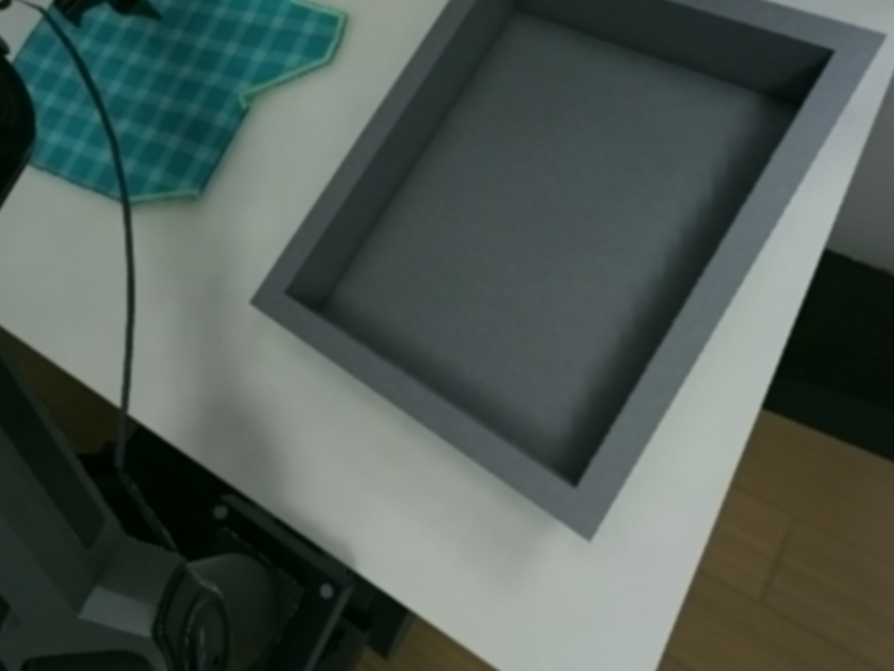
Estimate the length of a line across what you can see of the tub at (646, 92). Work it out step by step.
Physical size ≈ 29.3 cm
Edges: (393, 85), (739, 288)
Size in the image = √((739 − 393)² + (288 − 85)²) = 401 px
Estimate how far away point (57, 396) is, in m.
1.543
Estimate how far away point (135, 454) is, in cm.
117.7
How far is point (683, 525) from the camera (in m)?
0.430
